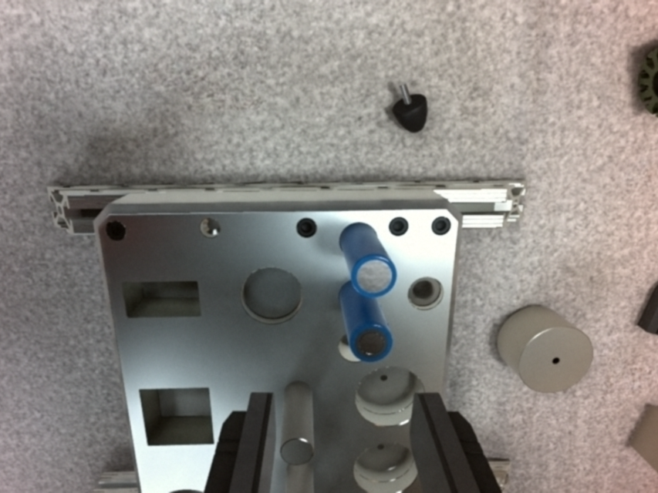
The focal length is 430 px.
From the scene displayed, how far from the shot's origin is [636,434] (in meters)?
0.340

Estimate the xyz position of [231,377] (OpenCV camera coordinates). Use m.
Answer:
(-0.053, 0.071, 0.233)

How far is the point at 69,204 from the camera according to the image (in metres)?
0.237

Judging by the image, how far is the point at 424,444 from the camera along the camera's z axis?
0.121 m

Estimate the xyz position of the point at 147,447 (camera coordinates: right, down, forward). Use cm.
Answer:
(-10.4, 11.6, 24.4)

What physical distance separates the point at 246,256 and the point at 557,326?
0.199 metres

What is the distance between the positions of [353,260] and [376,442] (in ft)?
0.445

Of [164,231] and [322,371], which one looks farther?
[322,371]

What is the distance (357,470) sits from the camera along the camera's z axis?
0.890 ft

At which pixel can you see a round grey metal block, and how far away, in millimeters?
[546,333], 275 millimeters

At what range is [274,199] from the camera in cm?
21.4

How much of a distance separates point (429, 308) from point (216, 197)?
125 millimetres

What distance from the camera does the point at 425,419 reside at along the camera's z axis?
0.393 feet

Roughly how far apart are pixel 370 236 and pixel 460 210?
0.092m

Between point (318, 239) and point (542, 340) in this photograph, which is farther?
point (542, 340)

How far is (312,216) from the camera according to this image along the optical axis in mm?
209

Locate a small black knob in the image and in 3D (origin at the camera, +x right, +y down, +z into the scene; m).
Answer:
(409, 114), at (0.045, -0.074, 0.241)

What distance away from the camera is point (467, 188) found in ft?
0.814

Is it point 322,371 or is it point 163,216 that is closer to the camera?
point 163,216
